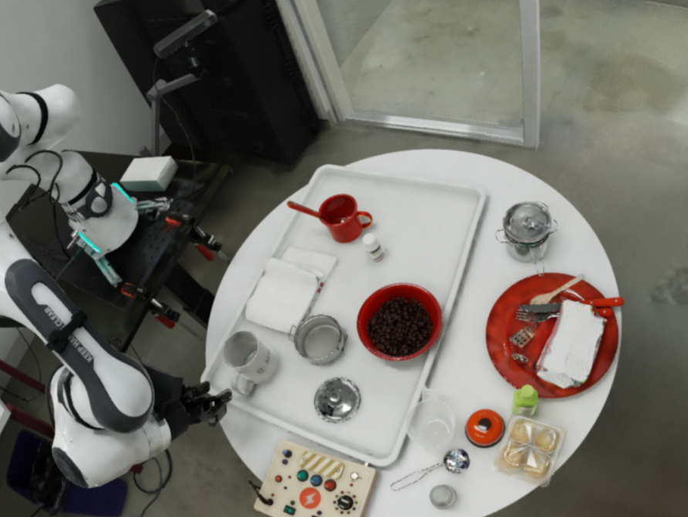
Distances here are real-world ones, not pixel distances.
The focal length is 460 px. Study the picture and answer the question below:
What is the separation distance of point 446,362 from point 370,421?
182 mm

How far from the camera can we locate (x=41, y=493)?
1334mm

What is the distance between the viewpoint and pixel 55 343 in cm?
46.8

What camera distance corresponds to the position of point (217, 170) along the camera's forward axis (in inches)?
44.50

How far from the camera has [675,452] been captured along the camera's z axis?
1.160 metres

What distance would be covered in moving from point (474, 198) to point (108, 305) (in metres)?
0.887

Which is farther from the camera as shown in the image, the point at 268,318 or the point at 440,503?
the point at 268,318

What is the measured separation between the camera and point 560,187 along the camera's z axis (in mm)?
1854

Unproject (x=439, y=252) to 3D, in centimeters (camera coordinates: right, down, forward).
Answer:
(20.7, -1.2, 98.8)

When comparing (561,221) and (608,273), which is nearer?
(608,273)

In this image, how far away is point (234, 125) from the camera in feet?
7.601

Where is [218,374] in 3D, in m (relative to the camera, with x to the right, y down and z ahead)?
(-0.274, 0.256, 0.972)

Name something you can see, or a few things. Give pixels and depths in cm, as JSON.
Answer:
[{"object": "orange desk bell", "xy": [482, 436], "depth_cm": 72.6}, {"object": "red mug", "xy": [335, 208], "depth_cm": 108.0}, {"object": "white mug", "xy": [242, 347], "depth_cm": 94.5}, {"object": "white folded cloth", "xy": [270, 302], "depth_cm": 100.8}, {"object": "wooden busy board", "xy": [339, 498], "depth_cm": 72.7}]

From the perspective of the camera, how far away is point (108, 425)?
50.4 cm

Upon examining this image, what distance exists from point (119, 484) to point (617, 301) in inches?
72.54

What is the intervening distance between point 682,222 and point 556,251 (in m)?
1.172

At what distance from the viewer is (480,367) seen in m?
0.830

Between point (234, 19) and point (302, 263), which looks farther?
point (234, 19)
